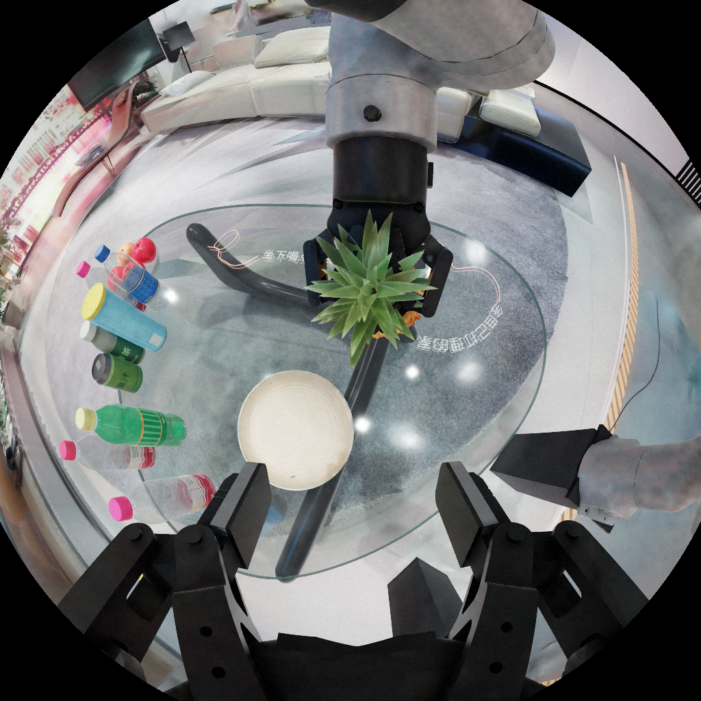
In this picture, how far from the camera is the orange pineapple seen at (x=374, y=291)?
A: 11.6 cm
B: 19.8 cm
B: 19.8 cm

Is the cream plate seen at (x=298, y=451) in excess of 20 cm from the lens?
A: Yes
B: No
A: Yes

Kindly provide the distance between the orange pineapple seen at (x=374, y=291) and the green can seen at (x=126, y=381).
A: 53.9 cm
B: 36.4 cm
A: 53.9 cm

